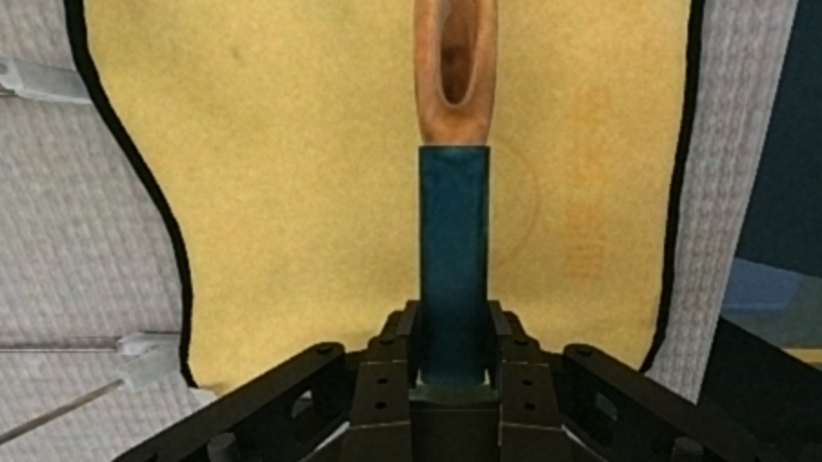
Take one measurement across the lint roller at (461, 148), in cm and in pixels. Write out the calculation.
Actual size ~ 2.6 cm
Edges: (418, 148), (491, 148)
Size in the image = 491 - 418 = 73 px
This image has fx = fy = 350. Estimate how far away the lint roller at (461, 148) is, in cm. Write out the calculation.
Depth = focal length * actual size / size in the image = 350 * 2.6 / 73 = 12.5 cm
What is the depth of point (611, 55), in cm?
17.5
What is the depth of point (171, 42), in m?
0.162
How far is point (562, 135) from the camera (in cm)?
18.6
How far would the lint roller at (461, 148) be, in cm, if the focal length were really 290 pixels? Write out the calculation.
Depth = focal length * actual size / size in the image = 290 * 2.6 / 73 = 10.3 cm
